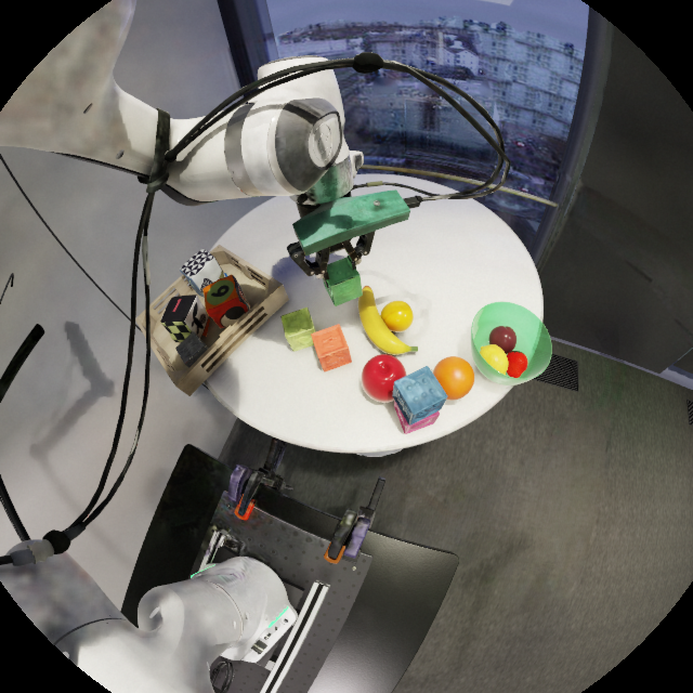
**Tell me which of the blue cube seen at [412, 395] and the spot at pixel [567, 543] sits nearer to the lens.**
blue cube seen at [412, 395]

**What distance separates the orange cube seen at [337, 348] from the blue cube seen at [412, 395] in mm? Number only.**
165

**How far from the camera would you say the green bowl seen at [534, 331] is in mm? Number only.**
446

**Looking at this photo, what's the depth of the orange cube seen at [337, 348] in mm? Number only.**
485

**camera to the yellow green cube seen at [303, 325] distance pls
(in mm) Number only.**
513

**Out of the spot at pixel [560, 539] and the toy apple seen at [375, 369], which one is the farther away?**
spot at pixel [560, 539]

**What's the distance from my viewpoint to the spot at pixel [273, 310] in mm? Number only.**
597

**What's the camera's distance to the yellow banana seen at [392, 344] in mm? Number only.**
496

